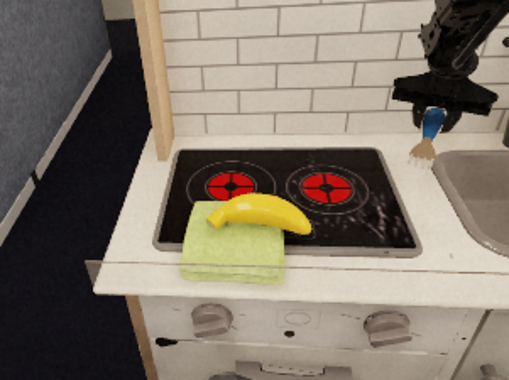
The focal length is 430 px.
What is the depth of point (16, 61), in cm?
137.3
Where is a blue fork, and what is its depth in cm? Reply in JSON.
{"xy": [425, 149], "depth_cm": 49.2}
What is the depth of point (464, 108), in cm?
47.4
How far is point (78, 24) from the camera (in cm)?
192.4
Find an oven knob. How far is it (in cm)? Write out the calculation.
Position in the image: (222, 320)
Opposite edges: (192, 321), (233, 317)
Size in the image = sqrt((233 - 192)**2 + (321 - 317)**2) = 41 px
True size ~ 4.3 cm
Distance from the camera = focal length * true size / size in the image = 430 * 4.3 / 41 = 45.1 cm
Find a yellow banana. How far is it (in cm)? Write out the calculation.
Position in the image: (262, 206)
Opposite edges: (216, 210), (304, 215)
Size in the image = sqrt((304 - 216)**2 + (215 - 210)**2) = 88 px
True size ~ 9.2 cm
Distance from the camera = focal length * true size / size in the image = 430 * 9.2 / 88 = 45.0 cm
